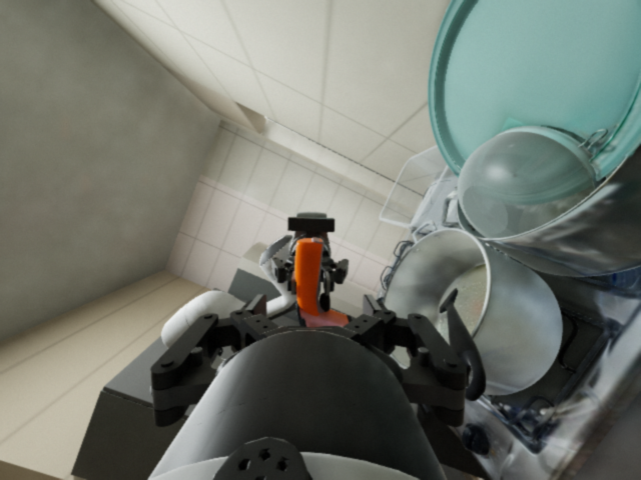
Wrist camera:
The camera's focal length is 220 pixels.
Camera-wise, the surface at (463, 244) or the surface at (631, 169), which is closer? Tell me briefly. That would be the surface at (631, 169).
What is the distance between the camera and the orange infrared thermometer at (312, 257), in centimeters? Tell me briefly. Approximately 27.7 cm.
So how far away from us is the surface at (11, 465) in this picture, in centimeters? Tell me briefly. Somewhere near 85.0 cm.
